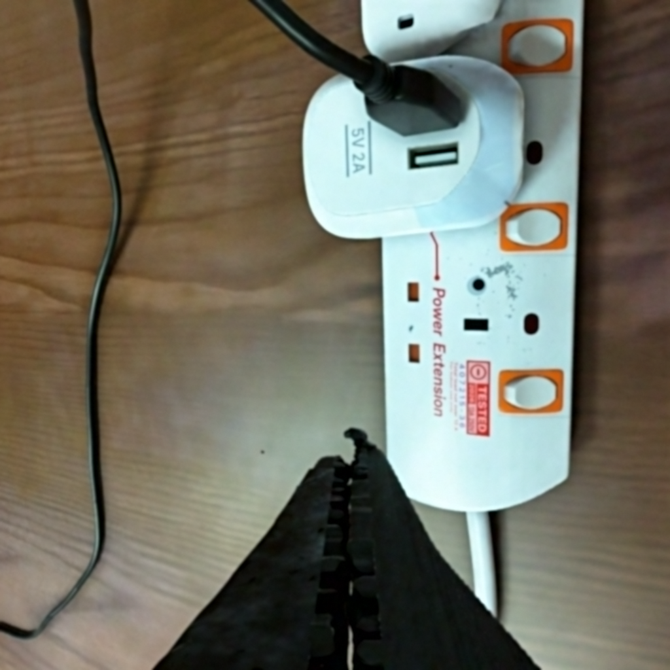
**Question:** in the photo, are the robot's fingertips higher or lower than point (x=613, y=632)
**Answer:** The robot's fingertips are higher in the photo.

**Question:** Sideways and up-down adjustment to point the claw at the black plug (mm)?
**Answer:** Adjust 14 millimetres to the right and 60 millimetres up.

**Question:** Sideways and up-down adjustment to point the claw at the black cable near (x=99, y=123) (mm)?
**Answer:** Adjust 109 millimetres to the left and 47 millimetres up.

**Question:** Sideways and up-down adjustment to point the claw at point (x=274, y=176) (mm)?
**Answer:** Adjust 36 millimetres to the left and 25 millimetres up.

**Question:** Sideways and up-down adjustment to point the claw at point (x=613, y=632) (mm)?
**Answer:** Adjust 102 millimetres to the right and 122 millimetres down.

